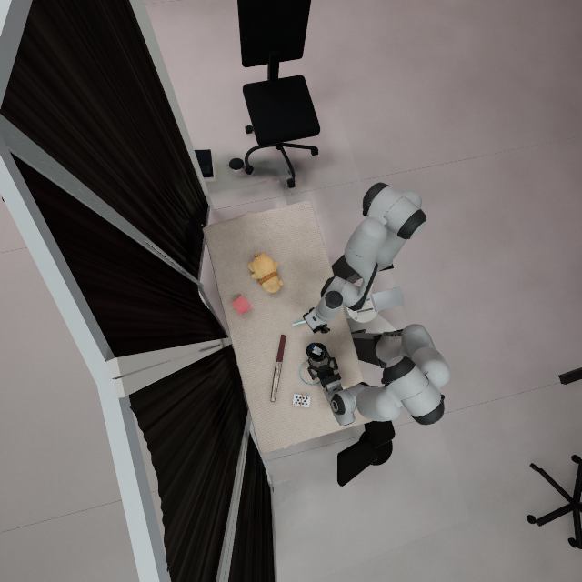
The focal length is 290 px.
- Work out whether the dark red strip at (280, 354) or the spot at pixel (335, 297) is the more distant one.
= dark red strip at (280, 354)
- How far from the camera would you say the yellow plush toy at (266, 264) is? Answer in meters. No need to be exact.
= 1.5
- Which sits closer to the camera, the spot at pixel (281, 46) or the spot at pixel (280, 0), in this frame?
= spot at pixel (280, 0)
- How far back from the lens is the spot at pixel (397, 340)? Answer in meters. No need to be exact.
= 1.4
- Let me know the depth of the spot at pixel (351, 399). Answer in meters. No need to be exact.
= 1.2
